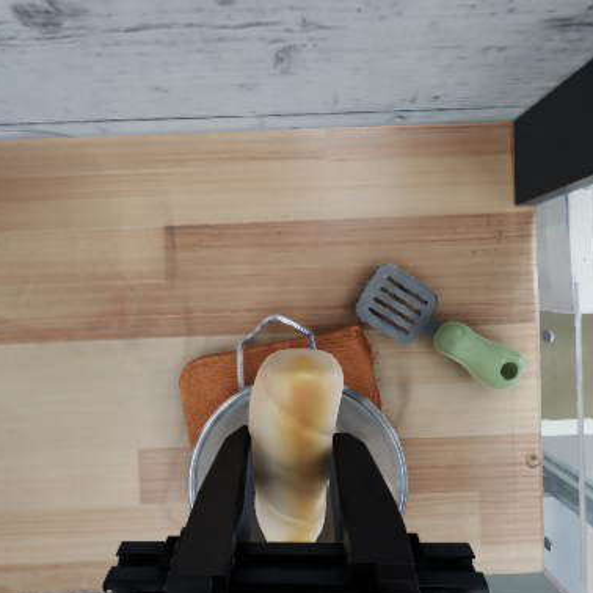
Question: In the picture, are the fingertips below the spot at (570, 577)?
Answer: No.

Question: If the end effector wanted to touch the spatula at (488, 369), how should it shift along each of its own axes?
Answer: Right by 9.4 centimeters / up by 1.0 centimeters / forward by 3.6 centimeters.

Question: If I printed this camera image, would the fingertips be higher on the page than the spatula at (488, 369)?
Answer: No.

